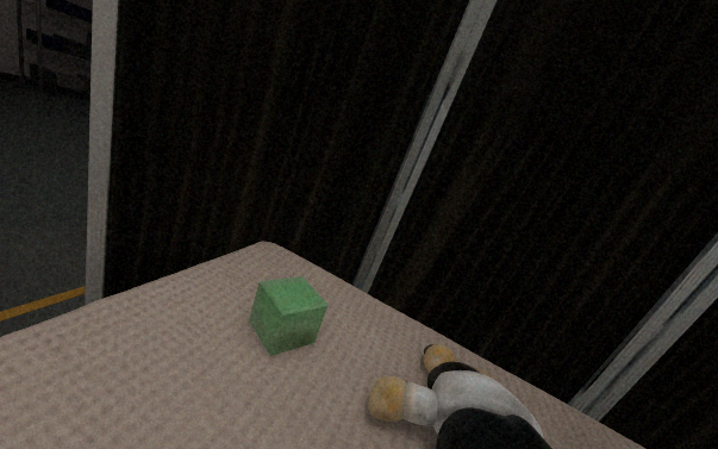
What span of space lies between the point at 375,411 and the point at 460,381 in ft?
0.25

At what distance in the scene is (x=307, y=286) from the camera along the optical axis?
310 mm

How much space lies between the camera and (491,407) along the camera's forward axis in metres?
0.22

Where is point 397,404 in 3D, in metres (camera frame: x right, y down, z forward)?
(0.032, 0.156, 0.240)

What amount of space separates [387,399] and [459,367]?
85mm

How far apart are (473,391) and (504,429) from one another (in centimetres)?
4.2

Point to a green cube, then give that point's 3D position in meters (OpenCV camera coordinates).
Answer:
[278, 326], at (-0.076, 0.099, 0.261)

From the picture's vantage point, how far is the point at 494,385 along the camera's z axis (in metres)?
0.24

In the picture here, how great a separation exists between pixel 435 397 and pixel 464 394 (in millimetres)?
26

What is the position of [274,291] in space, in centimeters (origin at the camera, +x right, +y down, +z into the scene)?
(-8.6, 7.1, 28.2)

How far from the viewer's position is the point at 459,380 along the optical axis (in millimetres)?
245

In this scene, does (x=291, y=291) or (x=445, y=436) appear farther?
(x=291, y=291)

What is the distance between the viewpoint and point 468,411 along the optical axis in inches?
8.32

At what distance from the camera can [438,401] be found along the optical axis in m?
0.24

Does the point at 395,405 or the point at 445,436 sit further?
the point at 395,405

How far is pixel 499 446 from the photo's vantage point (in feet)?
0.60

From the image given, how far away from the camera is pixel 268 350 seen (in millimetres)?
271

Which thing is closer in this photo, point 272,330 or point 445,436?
point 445,436
